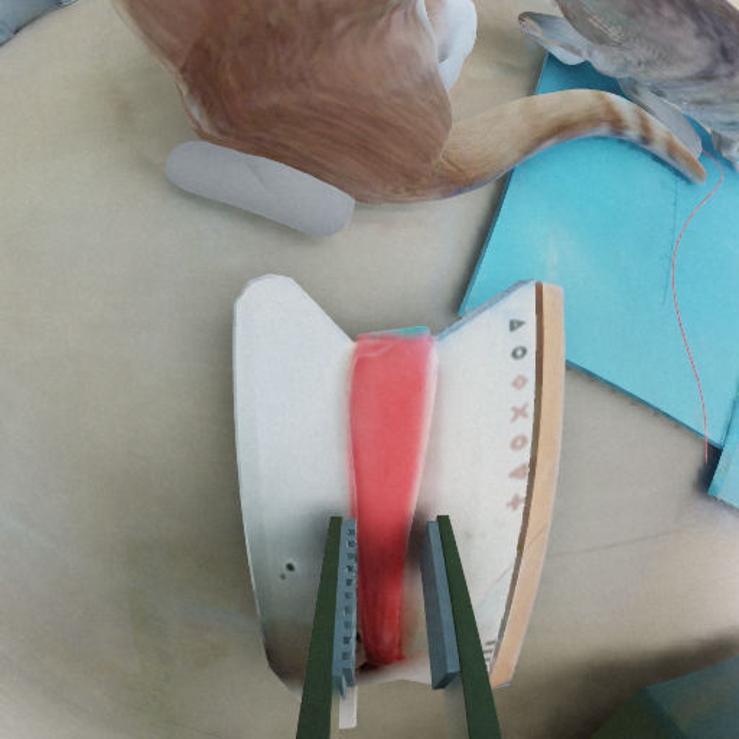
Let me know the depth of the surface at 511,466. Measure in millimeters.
Looks like 106 mm.

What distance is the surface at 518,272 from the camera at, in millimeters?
Looks like 146 mm.

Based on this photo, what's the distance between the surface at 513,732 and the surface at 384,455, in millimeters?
Around 282 mm, point to point.

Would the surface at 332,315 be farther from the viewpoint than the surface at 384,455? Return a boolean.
True

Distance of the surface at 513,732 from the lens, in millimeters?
159 mm, roughly.

